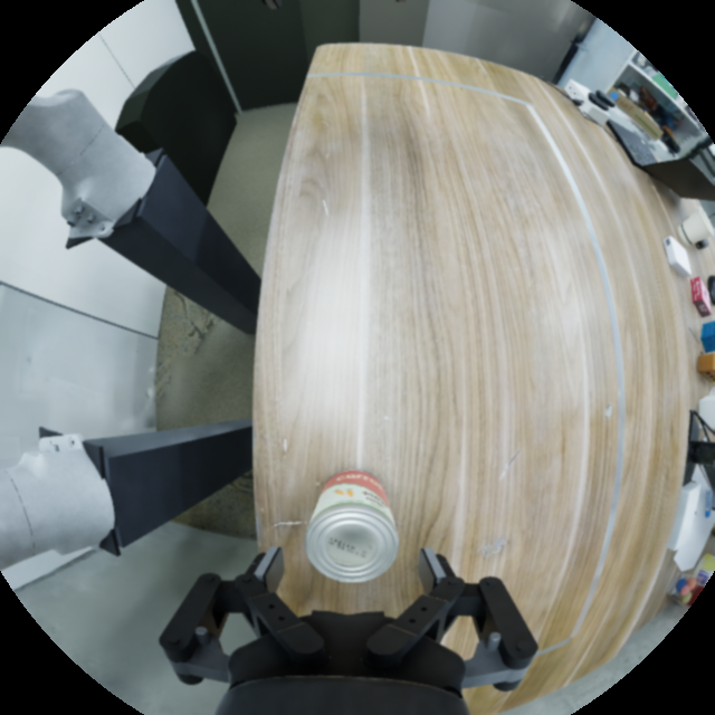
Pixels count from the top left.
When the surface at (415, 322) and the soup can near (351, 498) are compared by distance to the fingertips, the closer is the soup can near (351, 498).
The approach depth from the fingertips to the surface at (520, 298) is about 11cm.
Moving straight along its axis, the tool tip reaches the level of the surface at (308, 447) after 11cm.
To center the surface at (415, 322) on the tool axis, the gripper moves 6cm right and 18cm up.
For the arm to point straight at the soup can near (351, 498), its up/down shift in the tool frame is 3cm up.
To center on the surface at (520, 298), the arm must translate right.
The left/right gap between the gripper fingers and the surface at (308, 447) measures 4cm left.
